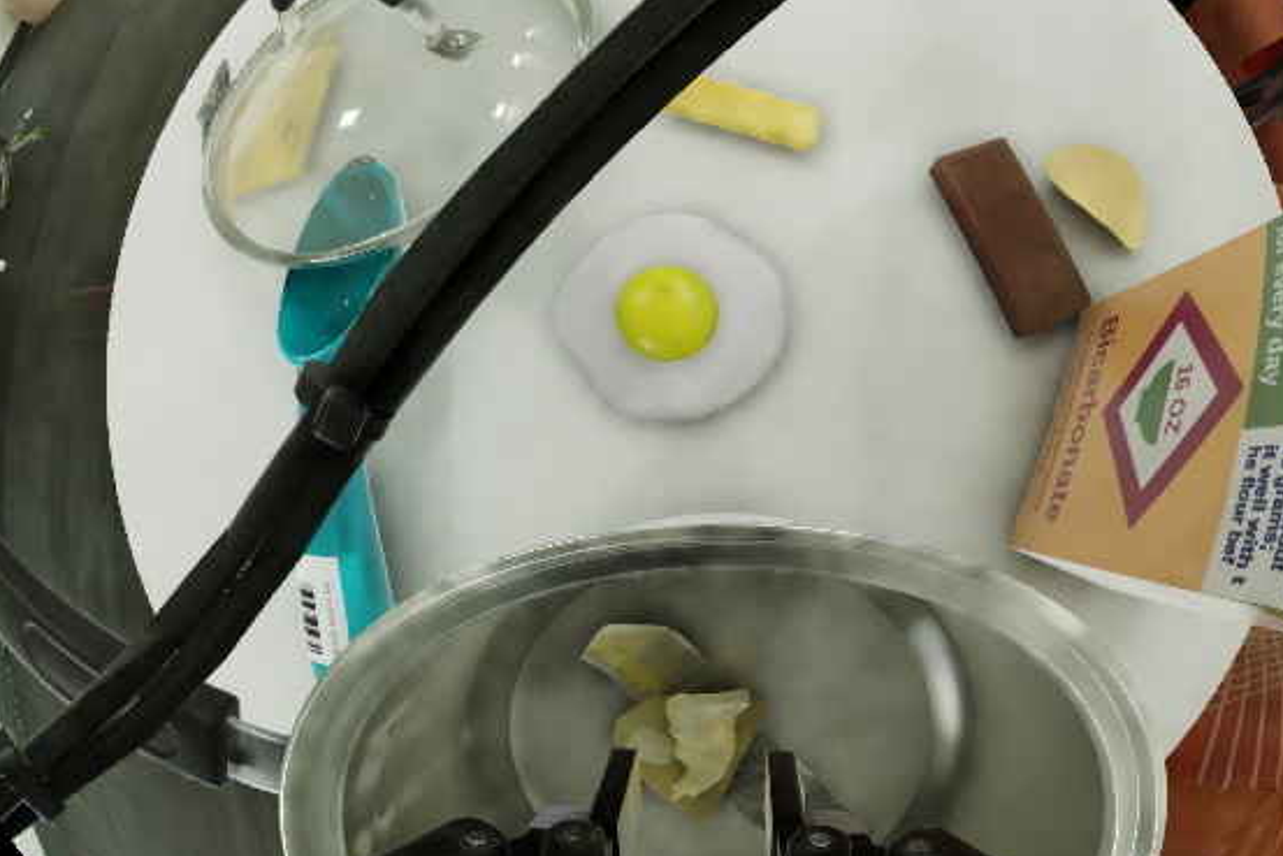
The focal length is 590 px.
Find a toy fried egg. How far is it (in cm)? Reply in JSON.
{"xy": [683, 351], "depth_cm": 17.2}
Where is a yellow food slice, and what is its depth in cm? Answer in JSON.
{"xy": [1124, 198], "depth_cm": 18.2}
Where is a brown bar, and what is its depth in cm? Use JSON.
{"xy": [1003, 237], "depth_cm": 17.7}
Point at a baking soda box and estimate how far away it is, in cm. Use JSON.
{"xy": [1263, 481], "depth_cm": 7.7}
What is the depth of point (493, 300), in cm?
18.3
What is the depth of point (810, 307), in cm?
18.3
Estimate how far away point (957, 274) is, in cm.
18.6
